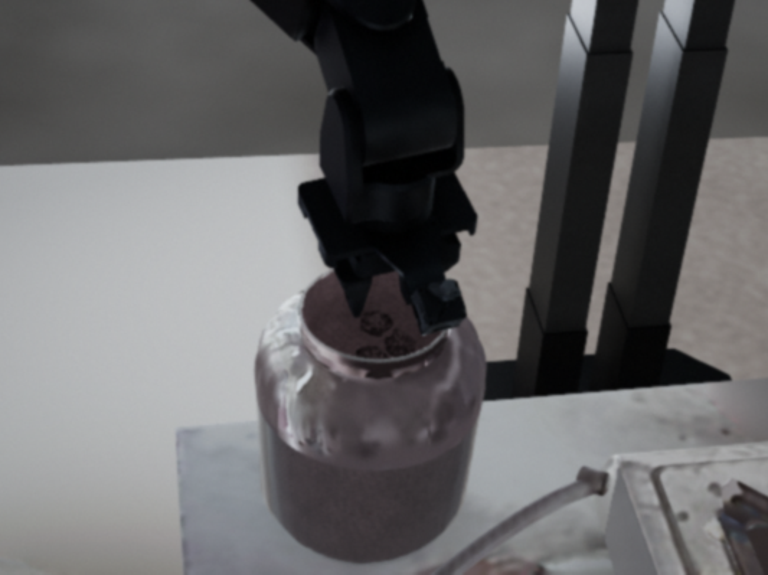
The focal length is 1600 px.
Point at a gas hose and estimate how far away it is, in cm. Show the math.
Position in the image: (555, 500)
Edge pixels: (439, 567), (607, 472)
Size in pixels = sqrt((607 - 439)^2 + (567 - 472)^2) = 193 px
Real size ≈ 12.7 cm
Depth = focal length * real size / size in pixels = 1600 * 12.7 / 193 = 105.3 cm
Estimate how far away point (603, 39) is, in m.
1.482
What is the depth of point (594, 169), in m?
1.575
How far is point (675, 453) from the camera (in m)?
1.061
